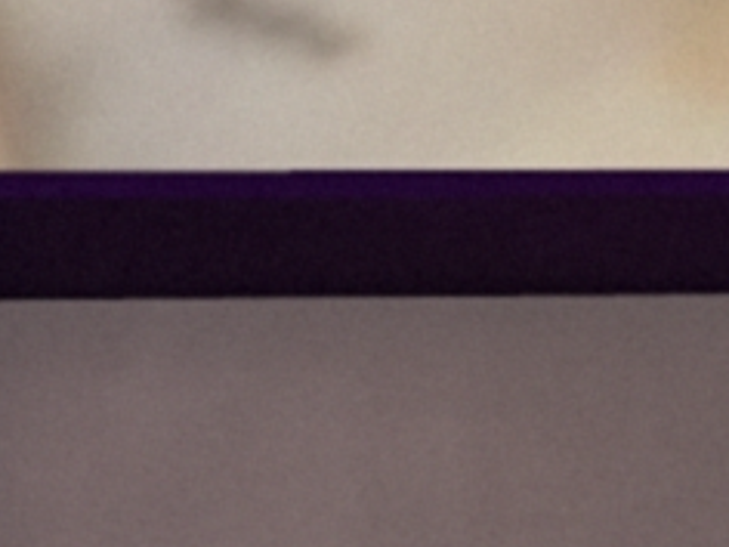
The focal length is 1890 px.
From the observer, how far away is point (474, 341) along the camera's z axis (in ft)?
0.501

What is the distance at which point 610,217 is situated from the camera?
13.8cm

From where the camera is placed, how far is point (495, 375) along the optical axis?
0.152 metres

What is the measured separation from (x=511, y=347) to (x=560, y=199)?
0.070ft

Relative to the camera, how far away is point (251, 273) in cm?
14.8

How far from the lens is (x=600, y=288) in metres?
0.153

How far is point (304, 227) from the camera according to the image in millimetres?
139

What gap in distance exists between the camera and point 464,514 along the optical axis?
0.148m

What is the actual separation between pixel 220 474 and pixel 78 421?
12 mm

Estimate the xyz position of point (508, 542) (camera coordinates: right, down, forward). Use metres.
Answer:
(0.011, 0.021, 0.148)

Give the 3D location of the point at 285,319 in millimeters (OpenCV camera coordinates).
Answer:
(-6, 4, 153)

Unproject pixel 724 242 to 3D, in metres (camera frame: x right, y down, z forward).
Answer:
(0.028, -0.002, 0.143)

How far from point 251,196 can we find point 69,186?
13 millimetres

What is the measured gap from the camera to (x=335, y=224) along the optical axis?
5.46 inches

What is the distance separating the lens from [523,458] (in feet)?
0.492
